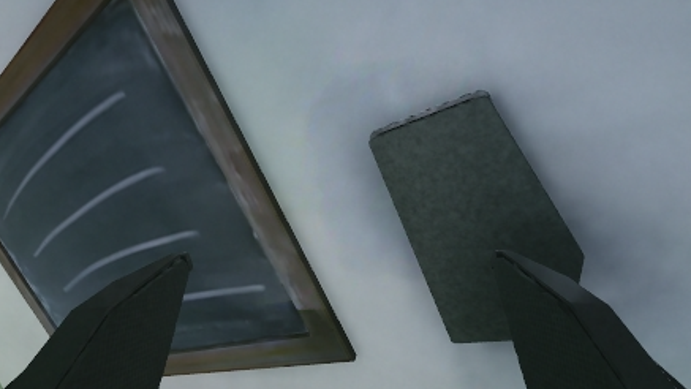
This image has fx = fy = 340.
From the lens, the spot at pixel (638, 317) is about 0.16 meters away.
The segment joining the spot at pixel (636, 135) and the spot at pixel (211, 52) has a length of 0.21 meters.
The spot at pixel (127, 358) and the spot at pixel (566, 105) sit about 0.17 meters from each other.
